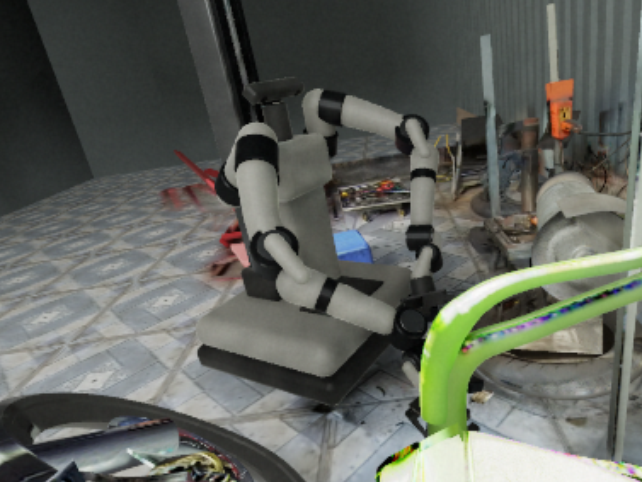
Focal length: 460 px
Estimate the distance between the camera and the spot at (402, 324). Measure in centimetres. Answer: approximately 79.9 centimeters
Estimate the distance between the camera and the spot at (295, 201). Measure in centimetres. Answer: approximately 116.0 centimeters
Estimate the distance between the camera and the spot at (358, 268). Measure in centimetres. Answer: approximately 141.1 centimeters
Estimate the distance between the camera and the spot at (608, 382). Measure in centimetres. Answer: approximately 91.8 centimeters
